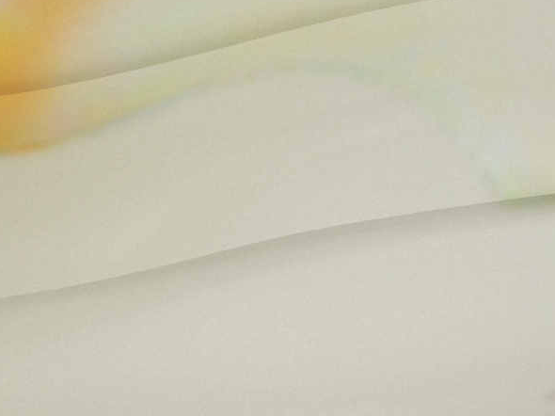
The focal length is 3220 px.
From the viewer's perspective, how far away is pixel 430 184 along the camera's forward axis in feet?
1.657

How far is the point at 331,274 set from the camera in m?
0.510

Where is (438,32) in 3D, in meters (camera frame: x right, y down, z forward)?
(0.024, -0.027, 0.488)

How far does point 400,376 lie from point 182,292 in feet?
0.124

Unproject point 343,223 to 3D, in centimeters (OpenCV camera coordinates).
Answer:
(1.0, 0.2, 50.5)

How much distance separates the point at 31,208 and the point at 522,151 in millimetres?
79

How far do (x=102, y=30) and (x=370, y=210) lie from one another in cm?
6.0

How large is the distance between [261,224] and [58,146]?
1.53 inches

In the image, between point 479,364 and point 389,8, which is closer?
point 389,8

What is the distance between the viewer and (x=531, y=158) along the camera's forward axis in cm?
50.6

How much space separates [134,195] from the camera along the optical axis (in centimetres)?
49.0

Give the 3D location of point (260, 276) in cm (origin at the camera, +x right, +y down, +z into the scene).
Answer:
(-0.3, 1.1, 50.8)

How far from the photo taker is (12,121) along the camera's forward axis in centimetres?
47.3

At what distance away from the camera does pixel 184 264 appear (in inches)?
19.86

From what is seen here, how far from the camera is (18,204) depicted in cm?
48.6

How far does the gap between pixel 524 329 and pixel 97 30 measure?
0.303ft

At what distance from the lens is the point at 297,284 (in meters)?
0.509

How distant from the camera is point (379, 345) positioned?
512 mm

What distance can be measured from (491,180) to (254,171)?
39mm
